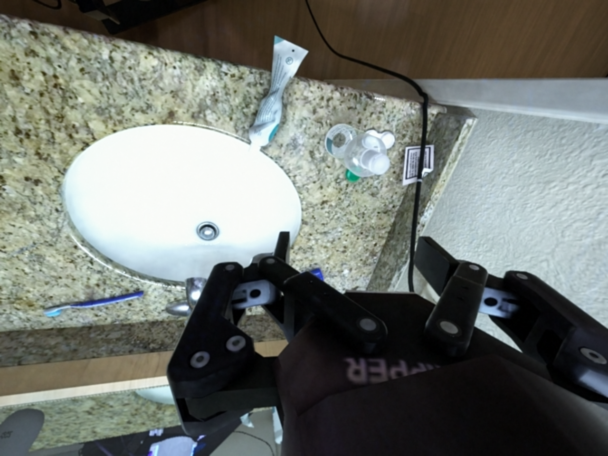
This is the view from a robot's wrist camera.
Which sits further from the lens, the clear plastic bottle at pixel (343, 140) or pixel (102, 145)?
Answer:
Pixel (102, 145)
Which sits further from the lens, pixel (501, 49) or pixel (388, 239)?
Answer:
Pixel (501, 49)
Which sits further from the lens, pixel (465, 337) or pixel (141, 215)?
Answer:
Pixel (141, 215)
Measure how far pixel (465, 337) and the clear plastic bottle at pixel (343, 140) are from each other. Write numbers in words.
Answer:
Thirteen inches
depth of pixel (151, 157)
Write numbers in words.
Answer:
Nineteen inches
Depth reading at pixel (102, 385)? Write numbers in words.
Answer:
Seventeen inches
